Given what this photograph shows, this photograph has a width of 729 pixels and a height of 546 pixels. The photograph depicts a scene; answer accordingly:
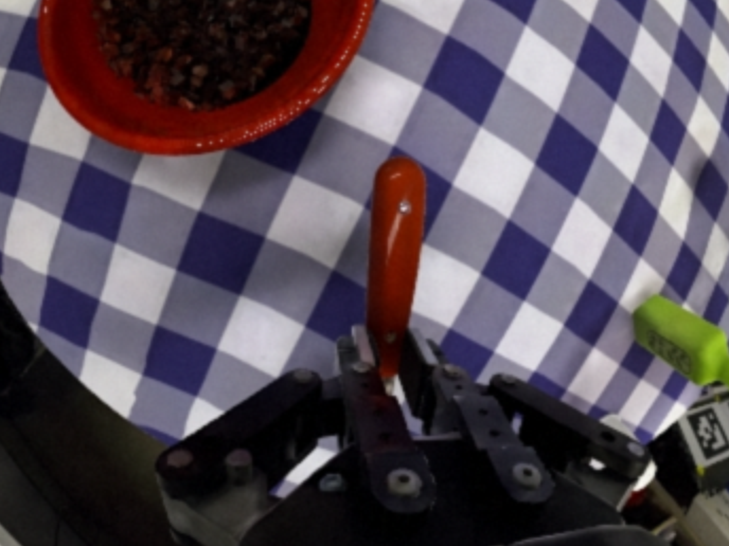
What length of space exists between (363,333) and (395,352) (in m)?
0.02

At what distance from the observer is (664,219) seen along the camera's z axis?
0.887 feet

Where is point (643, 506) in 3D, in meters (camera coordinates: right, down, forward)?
(1.084, 0.821, 1.086)

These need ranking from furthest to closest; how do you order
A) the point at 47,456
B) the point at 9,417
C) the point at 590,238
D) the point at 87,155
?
1. the point at 47,456
2. the point at 9,417
3. the point at 590,238
4. the point at 87,155

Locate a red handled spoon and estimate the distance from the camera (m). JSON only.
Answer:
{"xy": [386, 257], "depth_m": 0.148}

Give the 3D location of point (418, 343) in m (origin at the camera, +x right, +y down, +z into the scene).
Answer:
(0.020, 0.026, 0.149)

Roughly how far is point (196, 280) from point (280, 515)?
7.53 inches

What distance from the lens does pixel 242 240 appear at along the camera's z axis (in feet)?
0.75

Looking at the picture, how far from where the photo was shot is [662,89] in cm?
24.1

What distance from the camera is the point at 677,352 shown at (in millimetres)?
236

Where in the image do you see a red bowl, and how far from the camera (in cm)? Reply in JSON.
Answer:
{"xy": [155, 130], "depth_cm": 16.6}

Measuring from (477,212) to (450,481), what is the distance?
0.632 feet

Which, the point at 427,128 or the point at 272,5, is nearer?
the point at 272,5

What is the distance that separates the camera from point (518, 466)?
0.232ft

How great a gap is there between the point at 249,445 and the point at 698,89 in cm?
41.3

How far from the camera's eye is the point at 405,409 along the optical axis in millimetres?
277

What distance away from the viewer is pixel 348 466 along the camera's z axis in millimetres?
80

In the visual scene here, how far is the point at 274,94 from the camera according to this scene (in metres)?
0.19

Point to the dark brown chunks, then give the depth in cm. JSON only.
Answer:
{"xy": [174, 60], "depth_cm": 17.7}

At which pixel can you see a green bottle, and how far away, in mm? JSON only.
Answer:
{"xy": [677, 343], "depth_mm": 234}

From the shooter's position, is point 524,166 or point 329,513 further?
point 524,166
